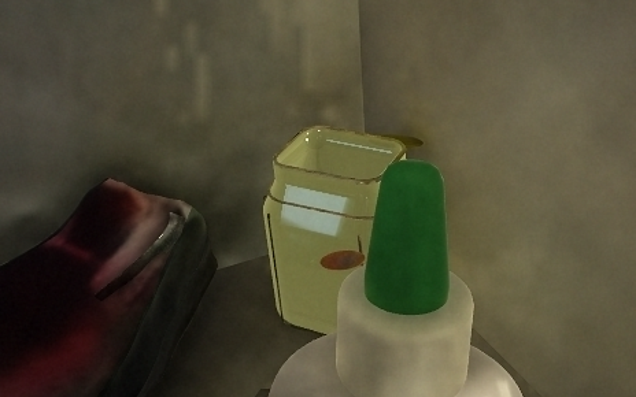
Work out whether the spot at pixel x=298, y=388 or the spot at pixel x=437, y=137 is the more distant one.
Answer:
the spot at pixel x=437, y=137
Measure how far the spot at pixel x=437, y=137 and the spot at pixel x=26, y=175 are from each other. Say it as you would aloud.
Answer:
seven inches
The spot at pixel x=602, y=244 is it farther from camera than the spot at pixel x=26, y=175?
Answer:
no
If I'm looking through this camera, how far away is the spot at pixel x=473, y=378? Say it as you would aloud.
Answer:
five inches
For this image, determine the depth of the spot at pixel x=558, y=23. Say it as you would aloud.
Answer:
eight inches
What distance separates the spot at pixel x=383, y=126 from the camera? Say it as you would aloud.
Answer:
fourteen inches
The spot at pixel x=558, y=23 to the spot at pixel x=473, y=378, how far? Say it as you would aloud.
Answer:
five inches
Please estimate how far the spot at pixel x=383, y=126 lies from the spot at pixel x=602, y=244. Say it as you would aloud.
Answer:
six inches
